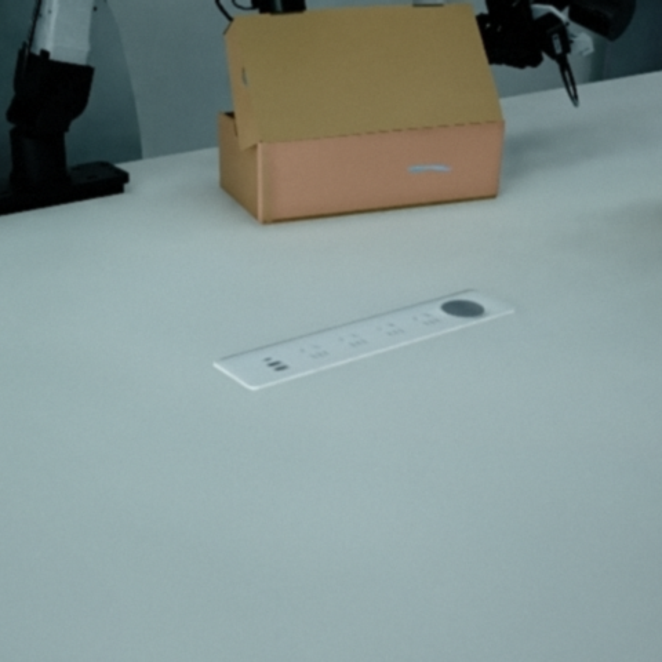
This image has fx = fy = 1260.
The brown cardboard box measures 32 centimetres across.
